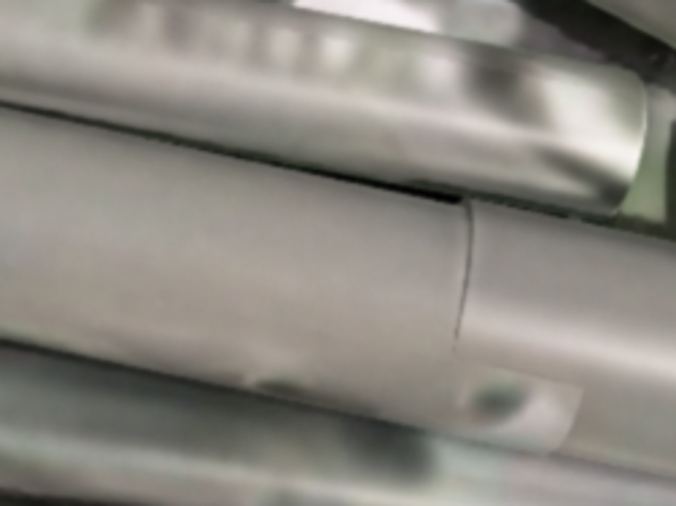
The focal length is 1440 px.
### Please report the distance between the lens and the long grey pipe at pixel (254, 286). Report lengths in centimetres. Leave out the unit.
14.7

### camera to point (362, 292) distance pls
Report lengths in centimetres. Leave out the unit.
14.8

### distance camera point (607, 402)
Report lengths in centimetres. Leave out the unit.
15.2

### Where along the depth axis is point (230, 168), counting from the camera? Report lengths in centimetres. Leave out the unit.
15.3

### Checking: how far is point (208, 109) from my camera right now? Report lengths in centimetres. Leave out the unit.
16.1

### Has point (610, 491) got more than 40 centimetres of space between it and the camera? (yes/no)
No

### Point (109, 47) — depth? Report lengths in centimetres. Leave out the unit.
15.7

